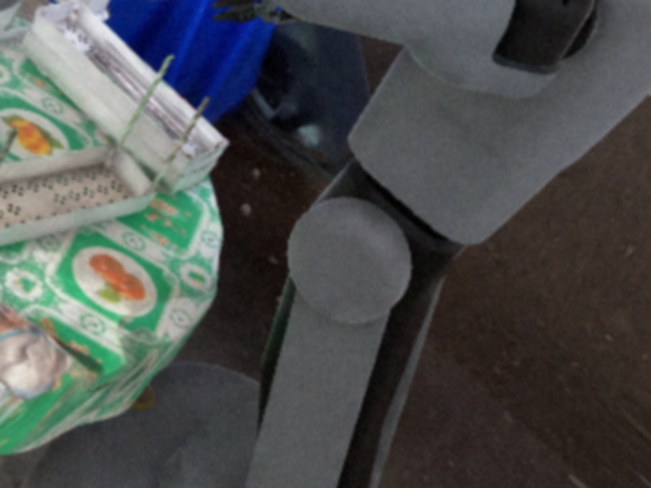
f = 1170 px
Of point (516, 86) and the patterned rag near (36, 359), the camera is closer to point (516, 86).
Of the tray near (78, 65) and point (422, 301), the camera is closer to point (422, 301).
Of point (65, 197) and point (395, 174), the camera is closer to point (395, 174).
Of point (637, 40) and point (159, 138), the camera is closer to point (637, 40).
